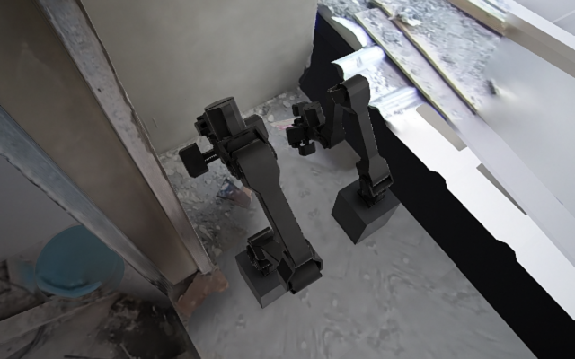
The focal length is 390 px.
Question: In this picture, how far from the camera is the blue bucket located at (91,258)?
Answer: 62.4 in.

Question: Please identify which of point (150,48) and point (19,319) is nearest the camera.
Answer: Point (150,48), it seems.

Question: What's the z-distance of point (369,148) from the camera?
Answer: 41.4 in, roughly.

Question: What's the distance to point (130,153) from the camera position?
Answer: 24.0 in, roughly.

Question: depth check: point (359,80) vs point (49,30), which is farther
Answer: Point (359,80) is further.

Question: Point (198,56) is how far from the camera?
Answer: Approximately 47.7 in.

